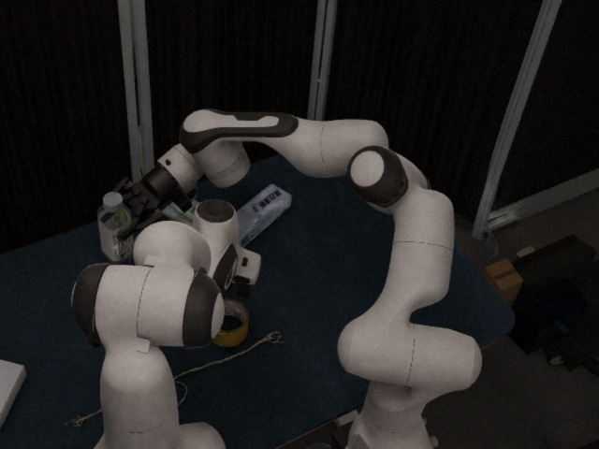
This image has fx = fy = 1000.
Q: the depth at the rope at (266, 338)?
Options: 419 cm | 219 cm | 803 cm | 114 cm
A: 219 cm
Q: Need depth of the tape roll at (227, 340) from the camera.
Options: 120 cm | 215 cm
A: 215 cm
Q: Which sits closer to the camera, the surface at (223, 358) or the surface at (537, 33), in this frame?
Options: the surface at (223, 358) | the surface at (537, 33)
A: the surface at (223, 358)
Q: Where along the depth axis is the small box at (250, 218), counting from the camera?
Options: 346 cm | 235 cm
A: 235 cm
